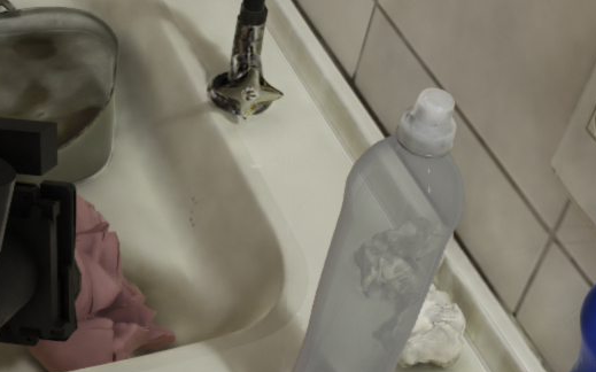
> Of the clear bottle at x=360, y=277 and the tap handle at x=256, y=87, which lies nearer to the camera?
clear bottle
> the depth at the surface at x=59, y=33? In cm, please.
102.8
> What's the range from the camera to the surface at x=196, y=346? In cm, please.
73.5
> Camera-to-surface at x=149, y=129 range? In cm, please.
99.2
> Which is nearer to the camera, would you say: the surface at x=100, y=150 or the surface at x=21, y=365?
surface at x=21, y=365
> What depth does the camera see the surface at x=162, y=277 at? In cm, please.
89.8
